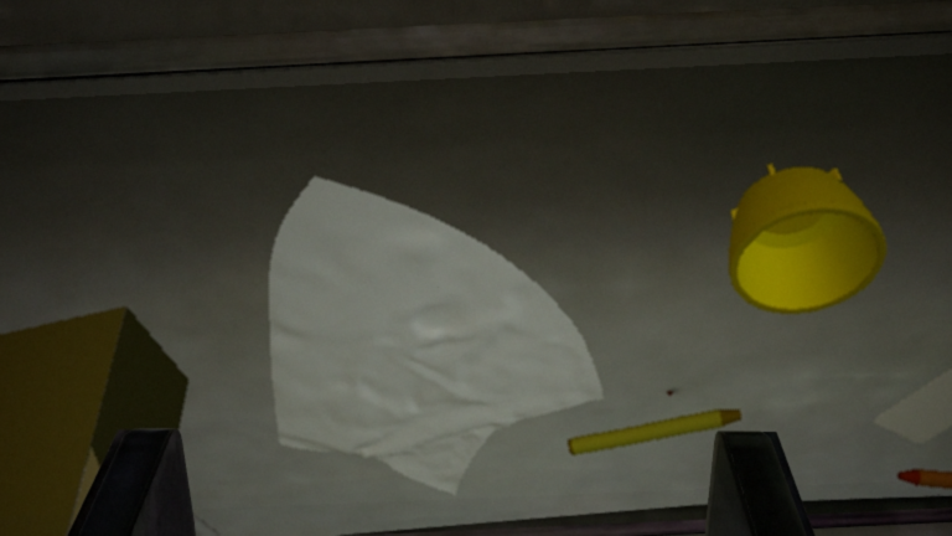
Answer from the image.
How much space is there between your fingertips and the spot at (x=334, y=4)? 0.269 metres from the fingertips.
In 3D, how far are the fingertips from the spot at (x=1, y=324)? Looks like 0.209 metres.
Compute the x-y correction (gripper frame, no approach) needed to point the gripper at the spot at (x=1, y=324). It's 0.130 metres left and 0.069 metres down in the gripper's frame.
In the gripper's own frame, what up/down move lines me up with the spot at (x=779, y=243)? Move the gripper 0.053 metres down.
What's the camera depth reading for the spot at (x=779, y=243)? Around 0.327 metres.
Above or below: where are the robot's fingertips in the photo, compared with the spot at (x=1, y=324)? In the photo, the robot's fingertips are below the spot at (x=1, y=324).
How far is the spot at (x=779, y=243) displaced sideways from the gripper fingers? Something like 0.091 metres right.
